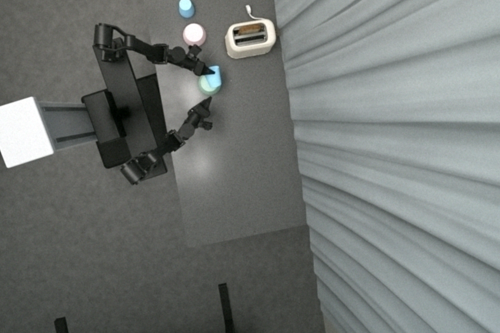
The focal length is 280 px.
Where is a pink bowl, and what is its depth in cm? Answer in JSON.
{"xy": [197, 31], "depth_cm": 137.2}
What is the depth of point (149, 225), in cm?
224.3
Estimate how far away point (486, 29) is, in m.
0.498
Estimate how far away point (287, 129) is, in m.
1.479
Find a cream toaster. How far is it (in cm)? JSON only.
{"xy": [268, 30], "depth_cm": 128.4}
